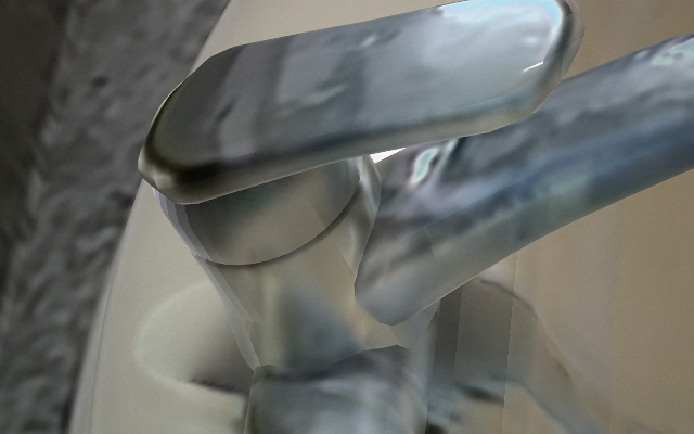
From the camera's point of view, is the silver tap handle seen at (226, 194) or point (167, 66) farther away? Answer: Point (167, 66).
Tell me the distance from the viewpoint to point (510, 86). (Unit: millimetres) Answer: 511 mm.
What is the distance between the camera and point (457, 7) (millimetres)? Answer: 541 mm.
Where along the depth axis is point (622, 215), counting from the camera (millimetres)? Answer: 709 mm.
